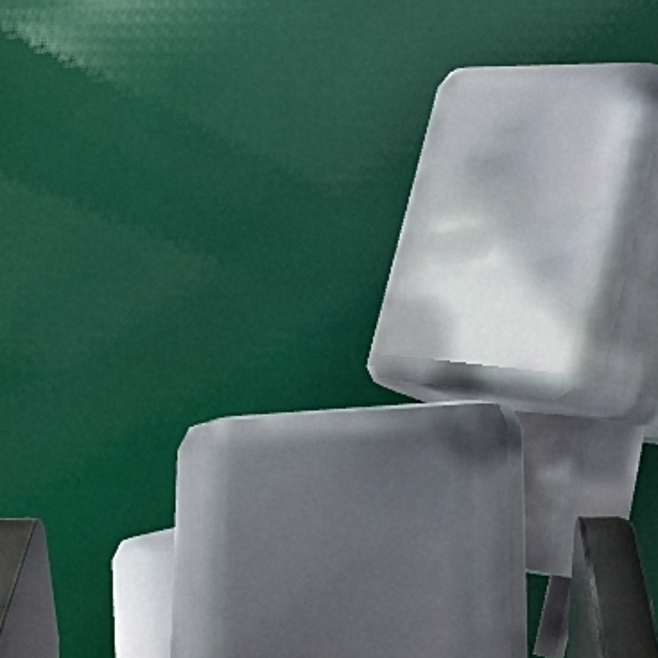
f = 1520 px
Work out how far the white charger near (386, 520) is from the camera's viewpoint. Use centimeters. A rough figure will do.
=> That's 16 centimeters.
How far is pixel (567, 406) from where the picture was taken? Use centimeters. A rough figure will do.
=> That's 18 centimeters.
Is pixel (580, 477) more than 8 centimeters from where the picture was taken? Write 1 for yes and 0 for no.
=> 1
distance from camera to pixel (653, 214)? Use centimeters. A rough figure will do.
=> Depth: 18 centimeters.
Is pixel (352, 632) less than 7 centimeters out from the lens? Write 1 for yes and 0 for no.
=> 0
